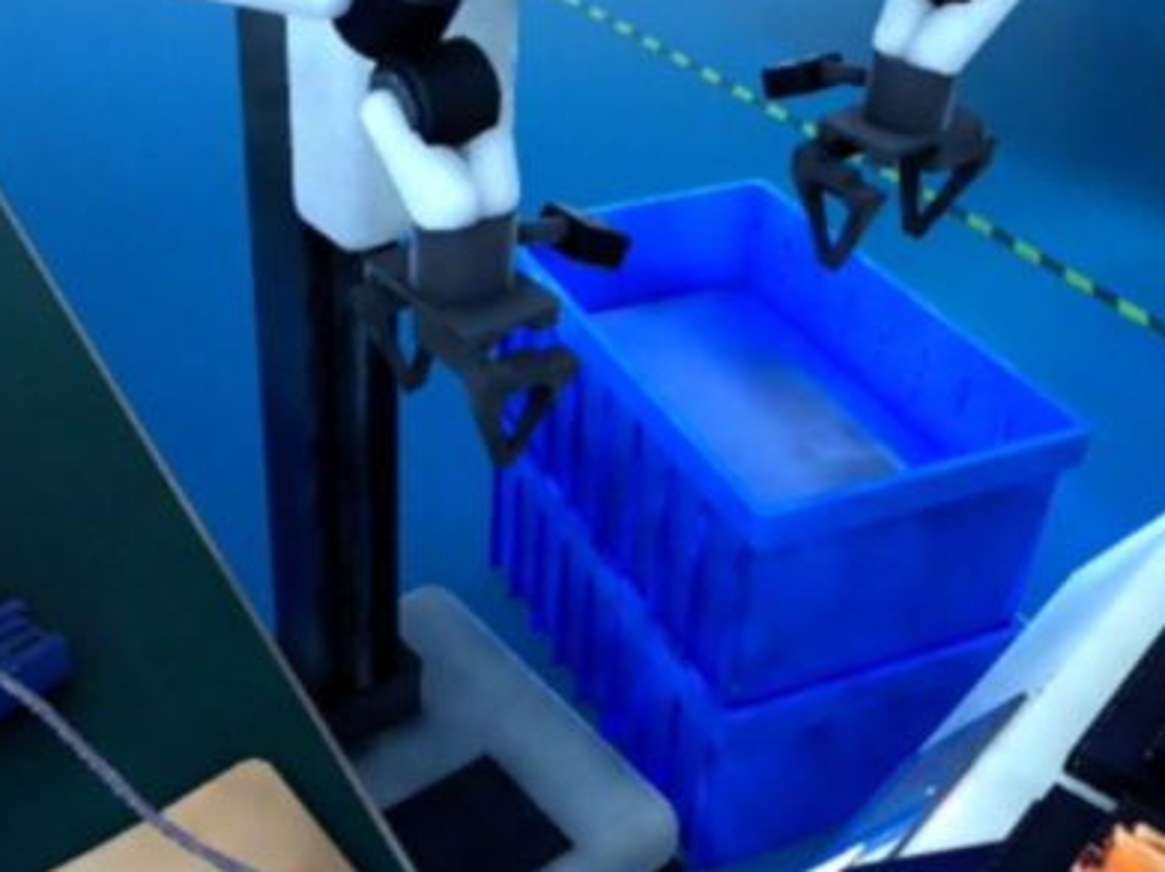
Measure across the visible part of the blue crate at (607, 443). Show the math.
Physical span ≈ 69.0 cm
Opposite edges: (633, 200), (954, 638)
Apparent span = √((954 - 633)² + (638 - 200)²) = 543 px
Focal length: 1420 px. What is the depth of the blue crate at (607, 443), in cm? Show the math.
Distance from the camera = focal length × physical span / apparent span = 1420 × 69.0 / 543 = 180.4 cm
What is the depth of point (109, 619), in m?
1.03
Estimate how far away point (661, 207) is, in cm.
193.2
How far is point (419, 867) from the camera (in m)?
1.46
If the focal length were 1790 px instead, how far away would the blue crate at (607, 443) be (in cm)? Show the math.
Distance from the camera = focal length × physical span / apparent span = 1790 × 69.0 / 543 = 227.5 cm
